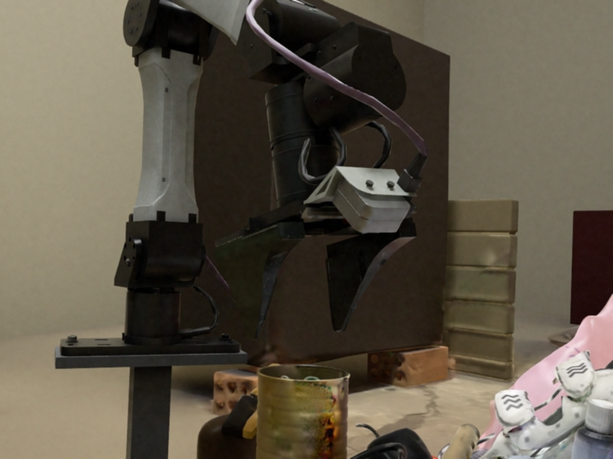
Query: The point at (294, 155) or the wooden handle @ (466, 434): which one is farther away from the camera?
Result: wooden handle @ (466, 434)
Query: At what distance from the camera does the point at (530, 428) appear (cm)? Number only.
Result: 62
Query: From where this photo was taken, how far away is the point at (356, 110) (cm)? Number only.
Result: 51
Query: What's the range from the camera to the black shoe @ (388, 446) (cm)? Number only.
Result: 71
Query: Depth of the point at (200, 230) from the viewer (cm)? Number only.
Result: 78
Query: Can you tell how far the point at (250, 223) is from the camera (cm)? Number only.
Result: 58
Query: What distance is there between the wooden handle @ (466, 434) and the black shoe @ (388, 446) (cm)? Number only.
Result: 10
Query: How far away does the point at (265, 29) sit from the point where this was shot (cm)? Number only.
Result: 57
